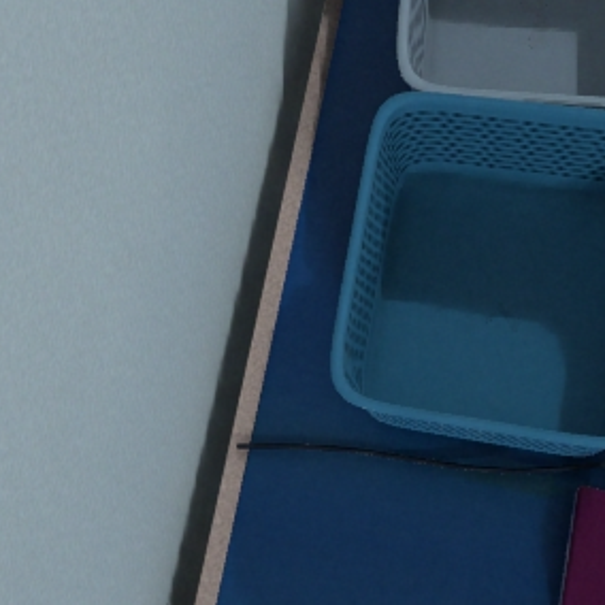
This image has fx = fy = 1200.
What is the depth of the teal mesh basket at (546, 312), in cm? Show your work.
Physical size ≈ 22.4 cm
Edges: (486, 442), (529, 102)
Apparent size = sqrt((529 - 486)^2 + (442 - 102)^2) = 343 px
Distance from the camera = focal length * physical size / apparent size = 1200 * 22.4 / 343 = 78.4 cm
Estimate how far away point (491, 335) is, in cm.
84.9
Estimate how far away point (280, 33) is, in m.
0.96
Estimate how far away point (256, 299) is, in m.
1.03
